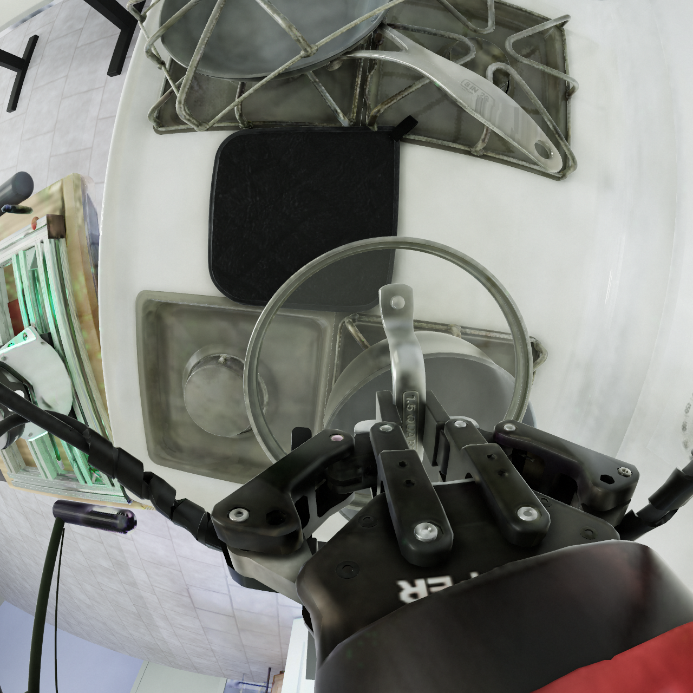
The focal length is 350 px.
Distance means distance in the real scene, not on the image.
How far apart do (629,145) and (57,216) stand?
77.7 cm

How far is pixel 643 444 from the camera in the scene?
0.657 feet

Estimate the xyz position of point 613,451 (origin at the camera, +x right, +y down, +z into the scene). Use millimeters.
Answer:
(272, 107, 274)

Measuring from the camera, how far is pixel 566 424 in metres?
0.352

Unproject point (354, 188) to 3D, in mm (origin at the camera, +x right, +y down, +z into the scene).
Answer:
(8, -143, 296)

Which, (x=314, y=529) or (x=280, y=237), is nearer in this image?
(x=314, y=529)

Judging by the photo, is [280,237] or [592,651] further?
[280,237]

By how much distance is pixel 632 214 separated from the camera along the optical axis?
26.4 cm

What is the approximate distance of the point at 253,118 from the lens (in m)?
0.299

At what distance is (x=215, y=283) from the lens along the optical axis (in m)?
0.320

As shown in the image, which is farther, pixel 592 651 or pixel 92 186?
pixel 92 186

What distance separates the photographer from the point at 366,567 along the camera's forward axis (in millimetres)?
65

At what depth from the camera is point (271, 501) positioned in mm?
84

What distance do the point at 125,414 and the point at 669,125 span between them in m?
0.676

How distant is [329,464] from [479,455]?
4.7 cm

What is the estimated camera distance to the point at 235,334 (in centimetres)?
36.0

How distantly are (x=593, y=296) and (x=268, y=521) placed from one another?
38.8cm
